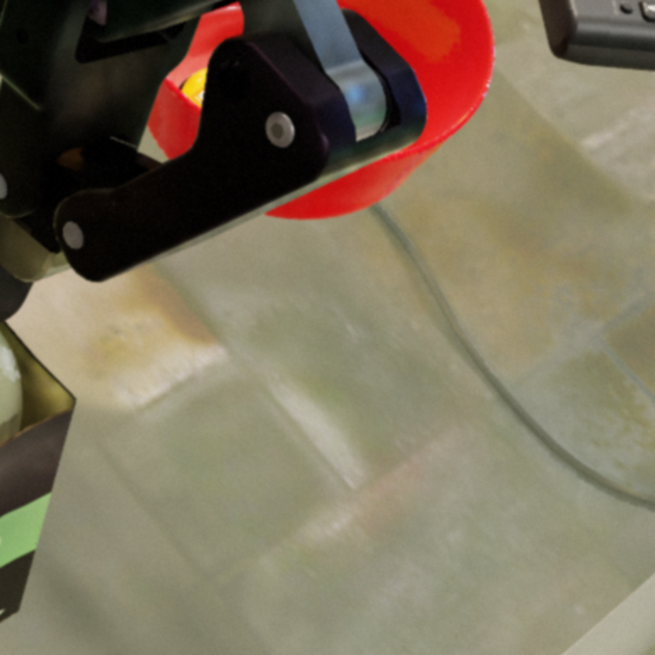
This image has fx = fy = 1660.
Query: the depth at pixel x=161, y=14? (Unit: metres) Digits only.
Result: 0.245
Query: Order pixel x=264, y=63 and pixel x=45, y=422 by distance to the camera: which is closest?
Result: pixel x=264, y=63
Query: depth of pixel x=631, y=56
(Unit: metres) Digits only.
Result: 0.601
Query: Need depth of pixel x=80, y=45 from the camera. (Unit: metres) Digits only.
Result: 0.260
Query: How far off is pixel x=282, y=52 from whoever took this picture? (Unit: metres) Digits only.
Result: 0.232
